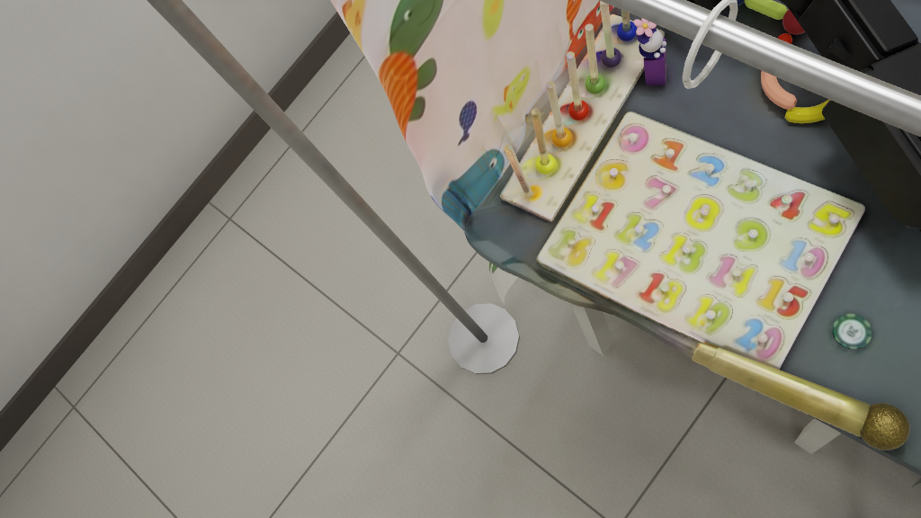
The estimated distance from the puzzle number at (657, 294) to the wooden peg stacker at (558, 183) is 191 mm.
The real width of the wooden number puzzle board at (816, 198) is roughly 305 mm.
